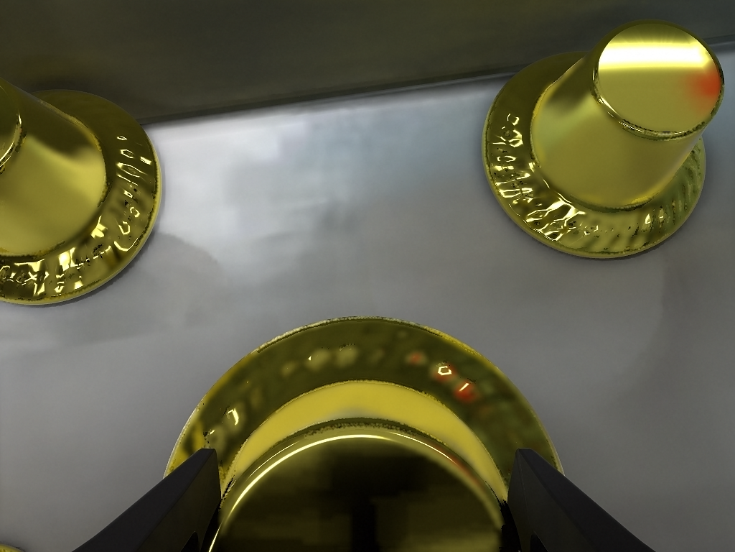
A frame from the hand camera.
**Question:** Is the gold cup located at (571,130) less than 33cm from where the fingers end?
Options: No | Yes
**Answer:** Yes

